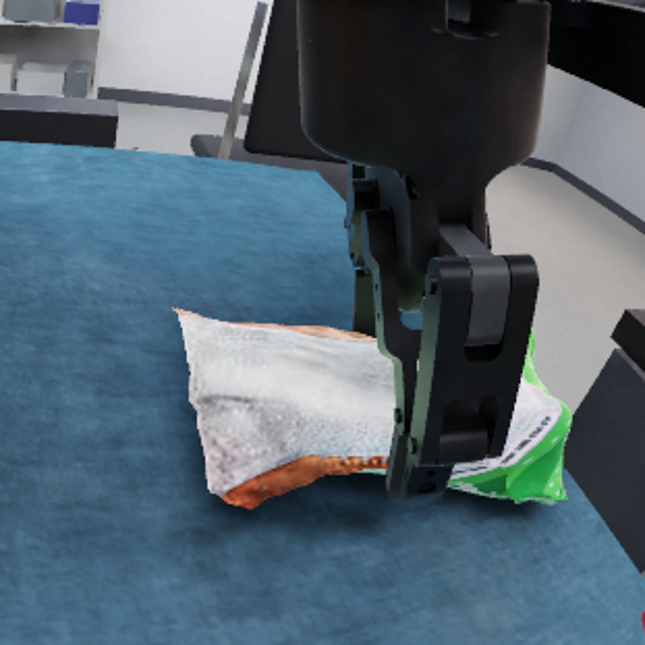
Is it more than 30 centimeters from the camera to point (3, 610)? No
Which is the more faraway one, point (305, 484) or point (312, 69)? Point (305, 484)
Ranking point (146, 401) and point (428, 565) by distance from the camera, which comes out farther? Point (146, 401)
